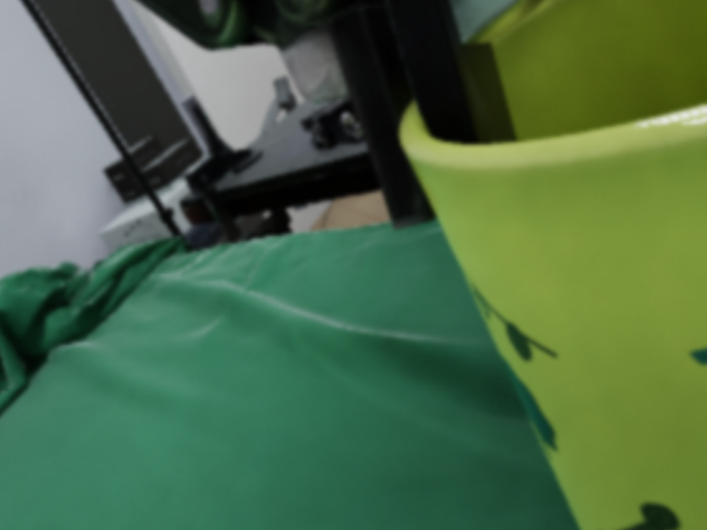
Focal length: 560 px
Between point 84,361 and point 274,495, which is nearer the lens? Answer: point 274,495
Check if point 6,176 is closer to camera than point 290,64. Answer: nope
Which of these two is further from the camera: point 133,414, point 452,391? Answer: point 133,414
